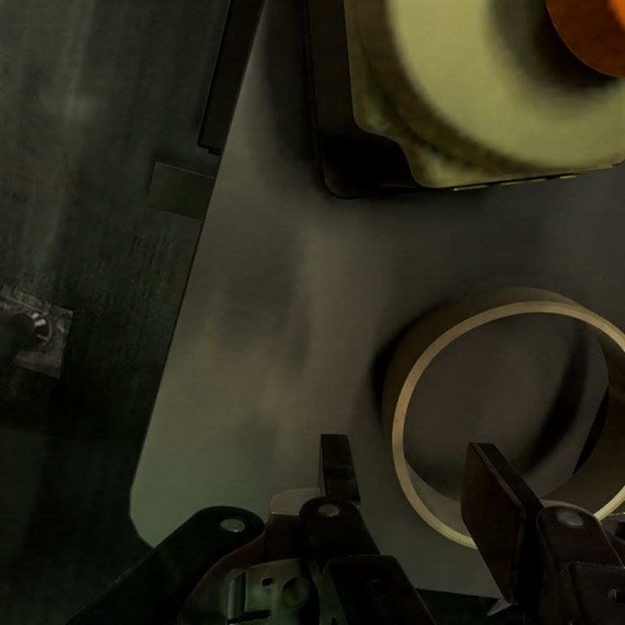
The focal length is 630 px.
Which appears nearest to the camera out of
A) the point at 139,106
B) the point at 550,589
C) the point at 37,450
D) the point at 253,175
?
the point at 550,589

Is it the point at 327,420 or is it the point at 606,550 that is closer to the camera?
the point at 606,550

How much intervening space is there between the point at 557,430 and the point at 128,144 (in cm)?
87.0

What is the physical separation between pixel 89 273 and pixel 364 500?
86.5 cm

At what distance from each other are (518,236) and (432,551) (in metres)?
0.118

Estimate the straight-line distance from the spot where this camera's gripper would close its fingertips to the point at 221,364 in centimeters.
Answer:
6.5

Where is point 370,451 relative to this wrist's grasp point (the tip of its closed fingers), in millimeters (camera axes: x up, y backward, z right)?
(-5, -48, -4)

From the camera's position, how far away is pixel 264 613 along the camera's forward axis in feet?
0.383

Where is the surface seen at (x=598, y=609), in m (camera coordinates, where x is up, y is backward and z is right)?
(-0.042, -0.091, 0.041)

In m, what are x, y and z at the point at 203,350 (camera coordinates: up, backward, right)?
(-0.012, -0.195, -0.034)

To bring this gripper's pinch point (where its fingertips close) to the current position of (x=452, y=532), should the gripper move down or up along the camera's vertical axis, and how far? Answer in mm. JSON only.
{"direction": "down", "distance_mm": 26}

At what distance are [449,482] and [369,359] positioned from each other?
58 mm

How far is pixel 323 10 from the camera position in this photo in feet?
0.527

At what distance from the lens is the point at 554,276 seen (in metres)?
0.218

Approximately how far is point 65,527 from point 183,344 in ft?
3.394

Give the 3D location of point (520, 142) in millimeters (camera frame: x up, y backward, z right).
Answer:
(35, -130, 43)

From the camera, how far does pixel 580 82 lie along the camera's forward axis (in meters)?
0.131

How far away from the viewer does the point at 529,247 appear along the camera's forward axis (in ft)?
0.699

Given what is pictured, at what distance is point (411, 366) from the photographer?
187 millimetres

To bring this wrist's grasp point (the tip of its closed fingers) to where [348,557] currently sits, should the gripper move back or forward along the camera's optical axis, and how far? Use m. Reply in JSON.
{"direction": "back", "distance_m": 0.070}

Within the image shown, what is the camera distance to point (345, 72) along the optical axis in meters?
0.152

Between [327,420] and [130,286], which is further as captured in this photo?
[130,286]

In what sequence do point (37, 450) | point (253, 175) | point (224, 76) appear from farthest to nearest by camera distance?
point (37, 450) > point (224, 76) > point (253, 175)

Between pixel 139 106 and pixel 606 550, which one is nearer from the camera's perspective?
pixel 606 550

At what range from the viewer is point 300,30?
7.06 inches

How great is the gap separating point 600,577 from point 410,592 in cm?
3.1

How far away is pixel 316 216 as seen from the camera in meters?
0.193
